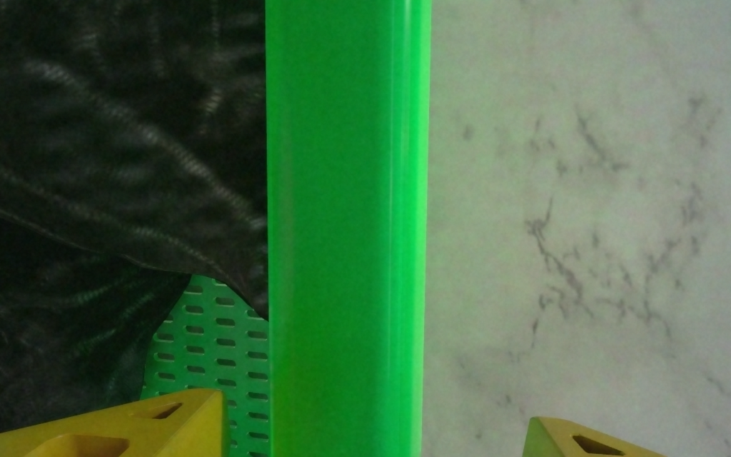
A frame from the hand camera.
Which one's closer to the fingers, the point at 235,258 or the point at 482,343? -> Relative to the fingertips, the closer of the point at 235,258 and the point at 482,343 is the point at 235,258.
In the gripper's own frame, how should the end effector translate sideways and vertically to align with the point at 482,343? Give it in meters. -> The sideways and vertical offset from the gripper's axis to the point at 482,343 is 0.030 m to the right and 0.041 m down.
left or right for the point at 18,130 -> Measured against the claw, the point at 18,130 lies left.
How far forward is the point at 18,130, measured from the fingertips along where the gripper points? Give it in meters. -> Projected onto the approach axis, the distance from the fingertips to the point at 18,130 comes to 0.038 m.
